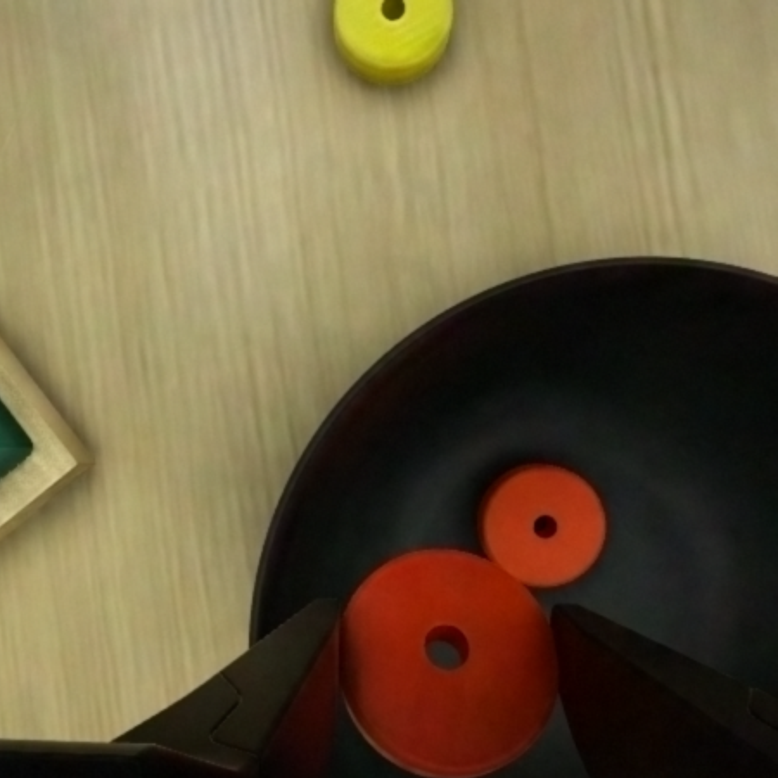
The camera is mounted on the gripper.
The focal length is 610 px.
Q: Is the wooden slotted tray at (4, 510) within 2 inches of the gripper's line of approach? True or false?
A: false
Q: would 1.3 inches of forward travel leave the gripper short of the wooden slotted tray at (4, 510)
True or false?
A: true
